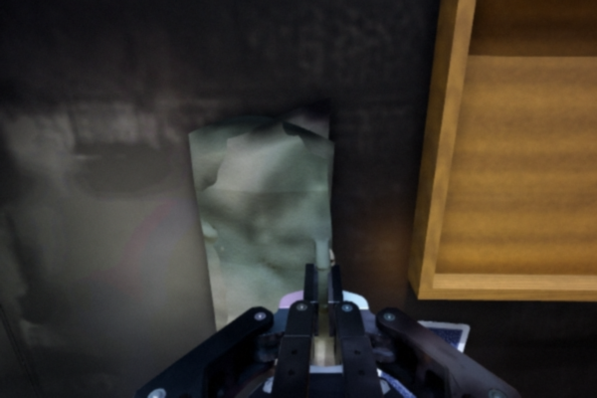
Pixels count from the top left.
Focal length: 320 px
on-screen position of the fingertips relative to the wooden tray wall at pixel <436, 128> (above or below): below
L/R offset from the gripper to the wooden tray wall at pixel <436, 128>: 61mm right
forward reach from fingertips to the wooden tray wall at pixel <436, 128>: 8mm
